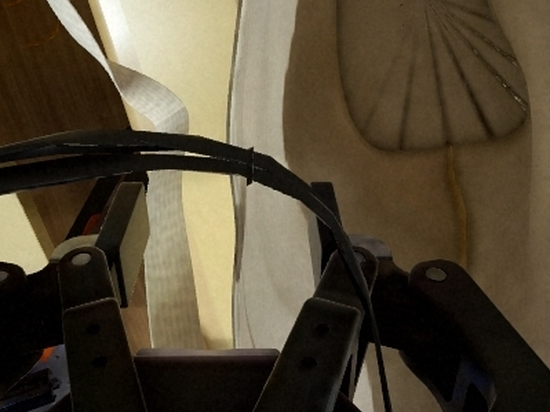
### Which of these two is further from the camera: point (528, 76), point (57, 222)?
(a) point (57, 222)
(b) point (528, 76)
(a)

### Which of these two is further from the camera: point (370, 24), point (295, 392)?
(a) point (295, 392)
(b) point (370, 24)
(b)

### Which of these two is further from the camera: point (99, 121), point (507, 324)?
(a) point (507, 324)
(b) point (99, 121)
(b)

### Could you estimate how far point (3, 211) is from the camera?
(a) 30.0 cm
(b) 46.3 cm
(b)

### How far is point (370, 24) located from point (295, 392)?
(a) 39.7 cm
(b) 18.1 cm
(a)

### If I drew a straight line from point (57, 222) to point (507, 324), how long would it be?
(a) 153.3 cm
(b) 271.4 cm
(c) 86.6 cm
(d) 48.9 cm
(a)

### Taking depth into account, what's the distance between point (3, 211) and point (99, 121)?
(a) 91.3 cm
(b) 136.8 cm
(a)

